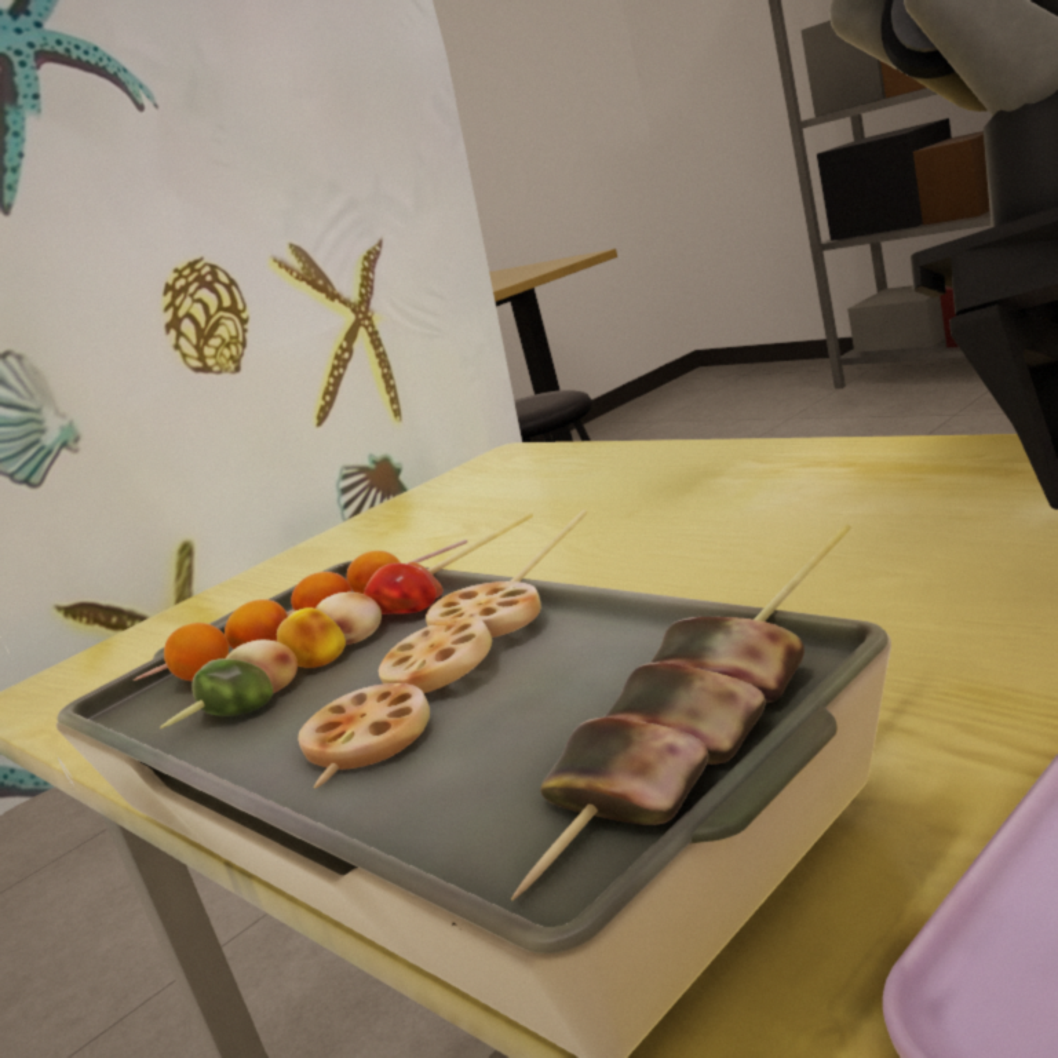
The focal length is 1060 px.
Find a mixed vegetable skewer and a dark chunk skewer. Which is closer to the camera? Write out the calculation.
Mixed vegetable skewer: at (405, 582), depth ≈ 55.3 cm
Dark chunk skewer: at (685, 708), depth ≈ 36.6 cm
Depths: 36.6 < 55.3
Answer: dark chunk skewer
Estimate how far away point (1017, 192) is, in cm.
38.1
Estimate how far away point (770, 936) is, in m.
0.368
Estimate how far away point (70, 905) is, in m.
1.922
